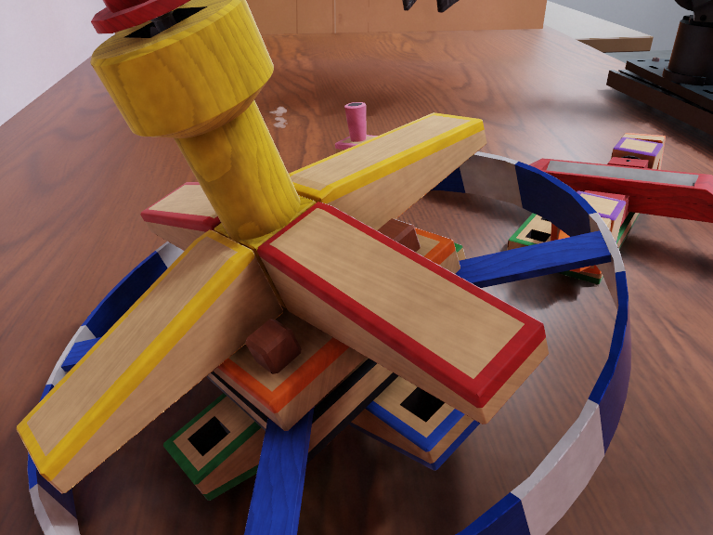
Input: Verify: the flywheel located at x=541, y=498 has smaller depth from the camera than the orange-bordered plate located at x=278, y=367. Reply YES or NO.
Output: YES
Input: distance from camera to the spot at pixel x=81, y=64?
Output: 92.8 centimetres
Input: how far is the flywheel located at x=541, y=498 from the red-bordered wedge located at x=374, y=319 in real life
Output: 6.9 centimetres
